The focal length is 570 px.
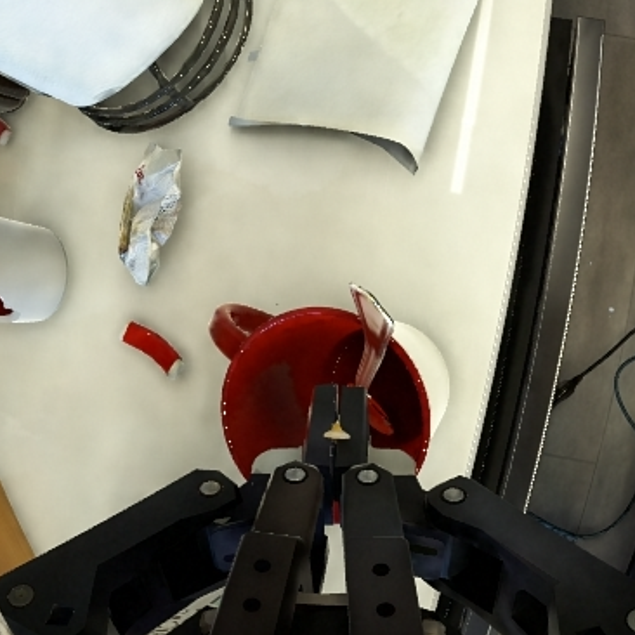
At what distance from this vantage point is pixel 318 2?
334 millimetres

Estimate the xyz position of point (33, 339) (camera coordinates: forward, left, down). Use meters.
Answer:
(0.433, 0.234, 0.022)

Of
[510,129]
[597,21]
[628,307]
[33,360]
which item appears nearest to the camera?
[510,129]

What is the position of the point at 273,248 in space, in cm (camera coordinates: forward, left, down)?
(35.6, 2.8, -4.3)

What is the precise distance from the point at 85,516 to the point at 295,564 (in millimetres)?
386

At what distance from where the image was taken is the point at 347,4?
329 millimetres

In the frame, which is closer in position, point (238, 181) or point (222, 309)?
point (222, 309)

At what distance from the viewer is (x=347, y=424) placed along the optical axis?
0.479ft

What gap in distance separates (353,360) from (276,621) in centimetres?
24.8

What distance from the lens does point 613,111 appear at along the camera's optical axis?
1031 millimetres

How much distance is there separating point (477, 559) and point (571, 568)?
34 millimetres

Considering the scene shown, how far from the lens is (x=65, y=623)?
0.299ft

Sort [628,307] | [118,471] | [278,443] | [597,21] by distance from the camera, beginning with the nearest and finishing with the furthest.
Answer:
[278,443]
[597,21]
[118,471]
[628,307]

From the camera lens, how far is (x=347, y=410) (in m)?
0.152

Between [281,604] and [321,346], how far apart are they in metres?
0.221

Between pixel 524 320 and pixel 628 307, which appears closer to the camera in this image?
pixel 524 320

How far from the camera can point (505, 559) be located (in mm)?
101

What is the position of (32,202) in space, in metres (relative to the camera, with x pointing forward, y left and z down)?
(0.435, 0.242, -0.091)

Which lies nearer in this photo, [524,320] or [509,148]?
[509,148]

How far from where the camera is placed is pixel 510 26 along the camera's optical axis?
0.301m

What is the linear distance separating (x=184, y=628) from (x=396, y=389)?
240 millimetres

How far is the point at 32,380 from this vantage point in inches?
17.10

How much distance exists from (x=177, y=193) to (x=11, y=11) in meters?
0.162
